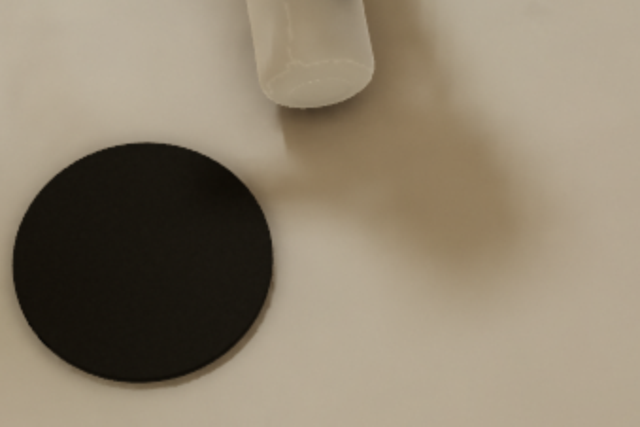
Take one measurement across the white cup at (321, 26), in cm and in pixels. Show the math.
Physical size: about 5.4 cm
Opposite edges: (253, 39), (365, 18)
Apparent size = sqrt((365 - 253)^2 + (39 - 18)^2) = 114 px
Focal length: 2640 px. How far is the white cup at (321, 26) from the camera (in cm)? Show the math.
Distance = focal length * physical size / apparent size = 2640 * 5.4 / 114 = 125.1 cm
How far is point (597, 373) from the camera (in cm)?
122.2
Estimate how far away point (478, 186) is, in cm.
126.5
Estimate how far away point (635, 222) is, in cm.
126.0
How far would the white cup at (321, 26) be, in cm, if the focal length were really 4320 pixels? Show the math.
Distance = focal length * physical size / apparent size = 4320 * 5.4 / 114 = 204.6 cm
